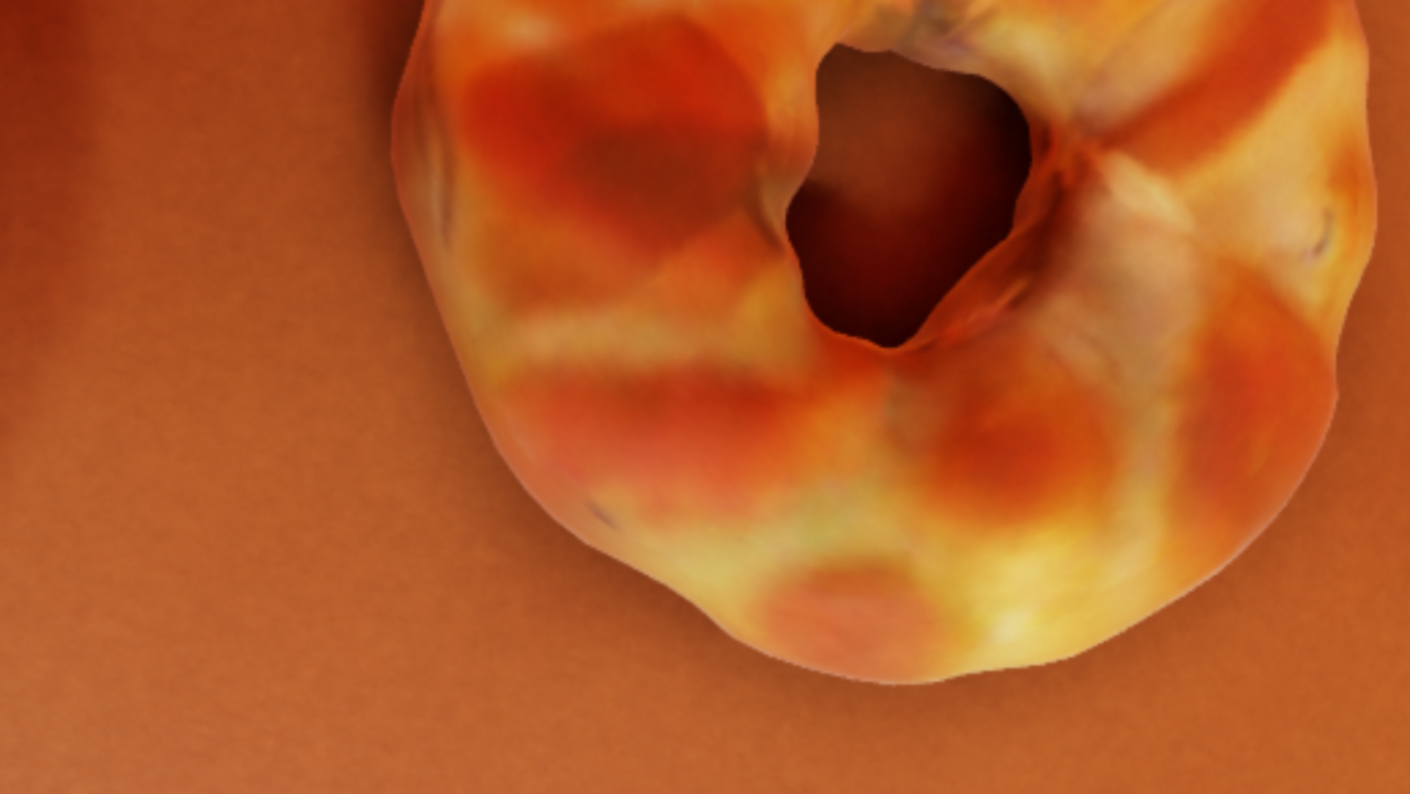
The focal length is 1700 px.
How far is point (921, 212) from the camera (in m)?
0.20
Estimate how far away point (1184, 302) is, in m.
0.17
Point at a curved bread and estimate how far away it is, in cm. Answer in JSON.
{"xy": [617, 121], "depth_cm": 15.7}
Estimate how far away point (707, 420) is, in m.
0.16
